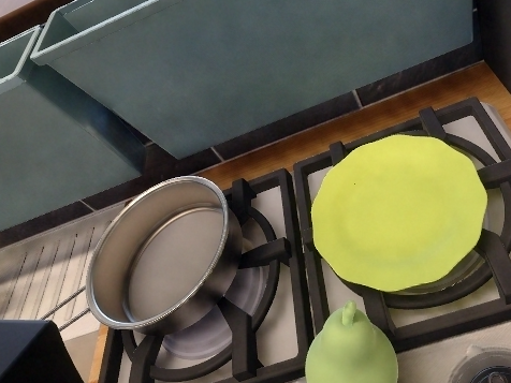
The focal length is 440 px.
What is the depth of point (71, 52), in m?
0.24
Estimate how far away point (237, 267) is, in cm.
25.9
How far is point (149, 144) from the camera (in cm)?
35.2
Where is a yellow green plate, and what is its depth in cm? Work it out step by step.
Pixel: (437, 204)
Opposite edges: (335, 272), (460, 153)
Span in the image = sqrt((460 - 335)**2 + (272 - 153)**2) = 173 px
Physical span ~ 9.5 cm
Depth = focal length * physical span / span in the image = 440 * 9.5 / 173 = 24.2 cm
